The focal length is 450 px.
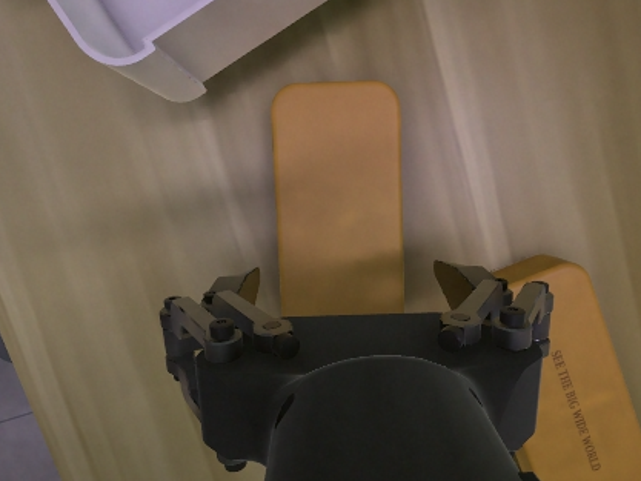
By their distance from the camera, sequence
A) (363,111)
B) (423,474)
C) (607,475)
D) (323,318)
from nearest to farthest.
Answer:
(423,474)
(323,318)
(363,111)
(607,475)

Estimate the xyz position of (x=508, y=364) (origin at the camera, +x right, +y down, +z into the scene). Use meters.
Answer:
(0.047, 0.031, 0.111)

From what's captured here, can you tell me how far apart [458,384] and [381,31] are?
221mm

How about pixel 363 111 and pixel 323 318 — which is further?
pixel 363 111

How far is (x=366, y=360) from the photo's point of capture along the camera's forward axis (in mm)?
91

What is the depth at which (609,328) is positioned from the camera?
0.277 meters

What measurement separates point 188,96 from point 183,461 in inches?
8.91

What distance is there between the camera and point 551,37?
255mm

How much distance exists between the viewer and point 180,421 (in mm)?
283

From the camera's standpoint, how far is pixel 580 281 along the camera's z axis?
0.238m

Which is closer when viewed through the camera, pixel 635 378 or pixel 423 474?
pixel 423 474

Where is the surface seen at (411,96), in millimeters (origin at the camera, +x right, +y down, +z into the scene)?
(53, -84, 259)

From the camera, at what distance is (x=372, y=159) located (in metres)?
0.230

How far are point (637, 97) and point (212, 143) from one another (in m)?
0.250

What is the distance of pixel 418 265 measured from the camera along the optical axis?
0.271 meters

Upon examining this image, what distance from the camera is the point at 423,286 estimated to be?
0.273m

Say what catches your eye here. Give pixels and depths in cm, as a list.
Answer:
- orange glasses case (315, 146): 22.9 cm

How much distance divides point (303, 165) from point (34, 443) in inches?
46.80
